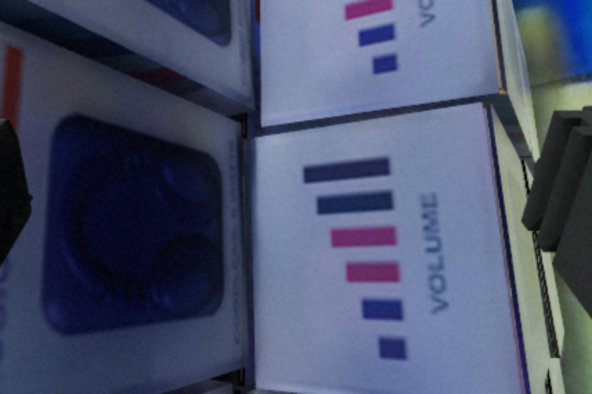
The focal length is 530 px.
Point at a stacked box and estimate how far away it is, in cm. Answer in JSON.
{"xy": [426, 267], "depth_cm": 17.3}
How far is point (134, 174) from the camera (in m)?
0.162
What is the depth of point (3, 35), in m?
0.130
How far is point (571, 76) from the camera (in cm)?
37.5
